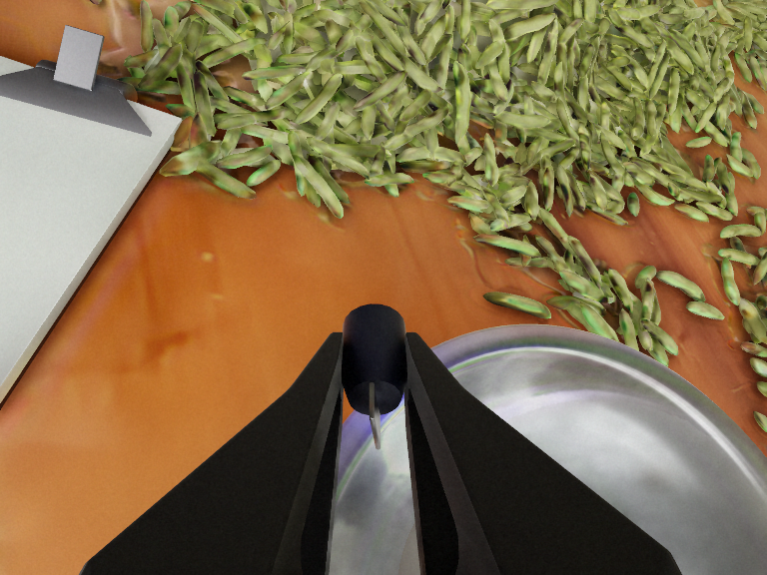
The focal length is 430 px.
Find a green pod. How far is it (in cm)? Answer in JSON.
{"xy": [259, 174], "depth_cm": 29.3}
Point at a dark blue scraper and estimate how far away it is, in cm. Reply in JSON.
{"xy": [366, 350], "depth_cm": 10.6}
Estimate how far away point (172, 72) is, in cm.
31.2
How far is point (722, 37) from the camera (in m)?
0.48
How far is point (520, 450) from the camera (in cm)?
6.2
